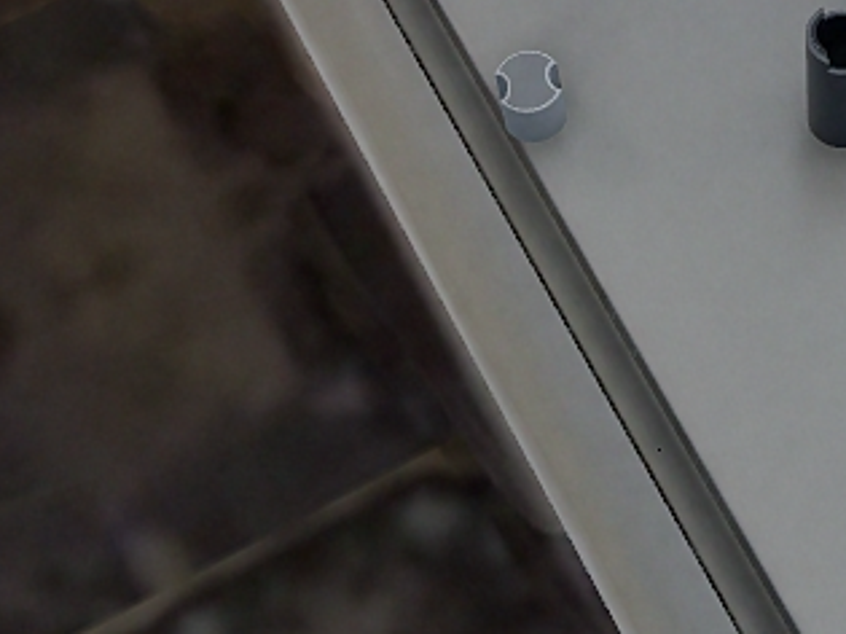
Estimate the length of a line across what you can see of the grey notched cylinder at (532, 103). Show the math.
Physical size ≈ 3.2 cm
Edge pixels: (522, 51), (540, 141)
Size in pixels = √((540 - 522)² + (141 - 51)²) = 92 px
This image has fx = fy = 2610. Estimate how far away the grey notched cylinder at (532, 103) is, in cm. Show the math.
Distance from the camera = focal length · physical size / size in pixels = 2610 · 3.2 / 92 = 90.8 cm
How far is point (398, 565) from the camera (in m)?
1.904
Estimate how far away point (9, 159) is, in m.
2.073
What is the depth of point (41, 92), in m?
2.102
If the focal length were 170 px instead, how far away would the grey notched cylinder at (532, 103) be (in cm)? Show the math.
Distance from the camera = focal length · physical size / size in pixels = 170 · 3.2 / 92 = 5.9 cm
